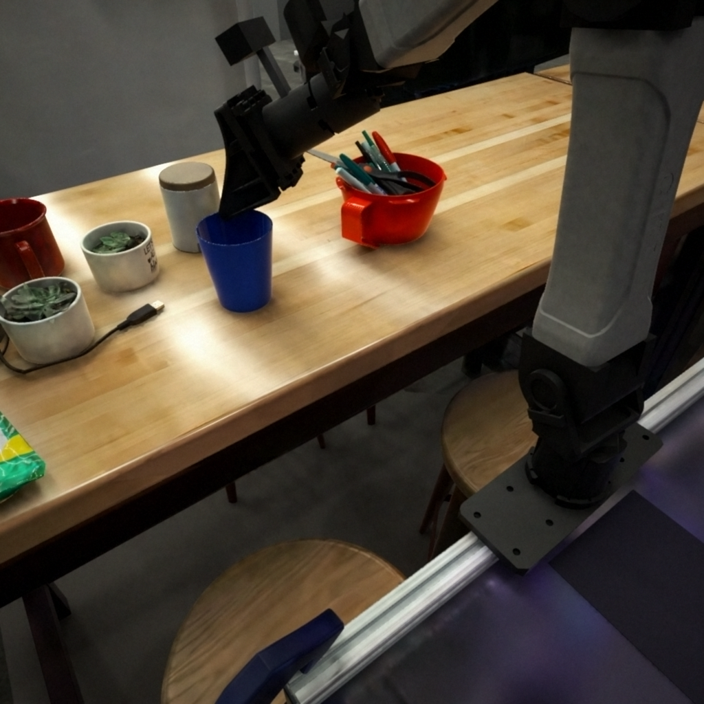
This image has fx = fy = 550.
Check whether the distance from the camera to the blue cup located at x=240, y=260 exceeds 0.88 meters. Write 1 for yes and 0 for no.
0
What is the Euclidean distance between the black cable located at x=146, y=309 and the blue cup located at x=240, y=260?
0.135 meters
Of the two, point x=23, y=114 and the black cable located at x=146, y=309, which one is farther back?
point x=23, y=114
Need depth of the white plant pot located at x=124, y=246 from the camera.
0.669 meters
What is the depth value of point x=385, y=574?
0.723 meters
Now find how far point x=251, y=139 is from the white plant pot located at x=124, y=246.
0.236 meters
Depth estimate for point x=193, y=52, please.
1.657 meters
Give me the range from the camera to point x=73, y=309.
0.548 meters
